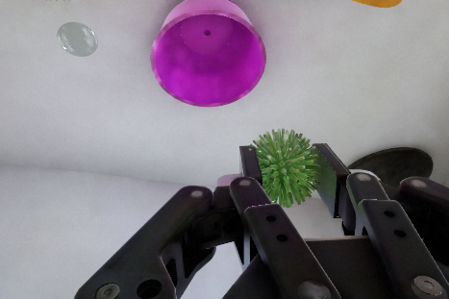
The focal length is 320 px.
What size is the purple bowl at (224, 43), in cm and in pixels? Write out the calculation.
Real size ~ 5.8 cm
Edge pixels: (169, 13), (244, 95)
Size in the image = sqrt((244 - 169)**2 + (95 - 13)**2) = 111 px
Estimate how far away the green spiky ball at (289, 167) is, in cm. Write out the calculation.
Real size ~ 4.0 cm
Edge pixels: (277, 128), (300, 203)
Size in the image = sqrt((300 - 277)**2 + (203 - 128)**2) = 78 px
Distance = focal length * real size / size in the image = 320 * 4.0 / 78 = 16.4 cm
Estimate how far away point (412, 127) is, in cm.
27.0
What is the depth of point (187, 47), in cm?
19.5
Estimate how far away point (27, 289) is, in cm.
20.5
